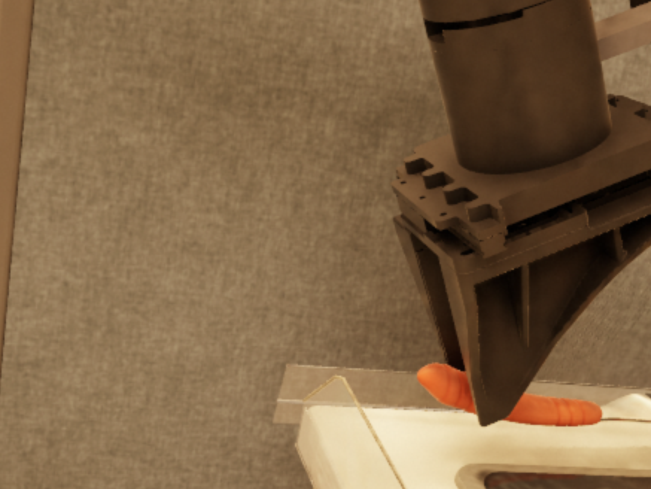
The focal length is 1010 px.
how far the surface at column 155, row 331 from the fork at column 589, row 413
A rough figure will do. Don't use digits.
Nine inches
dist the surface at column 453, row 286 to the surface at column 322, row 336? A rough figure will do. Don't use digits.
Nine inches
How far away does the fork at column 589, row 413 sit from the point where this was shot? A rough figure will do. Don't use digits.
Seventeen inches
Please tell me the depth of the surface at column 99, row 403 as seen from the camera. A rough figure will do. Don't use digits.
Twenty-two inches
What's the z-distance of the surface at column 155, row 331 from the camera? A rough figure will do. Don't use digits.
Twenty-two inches
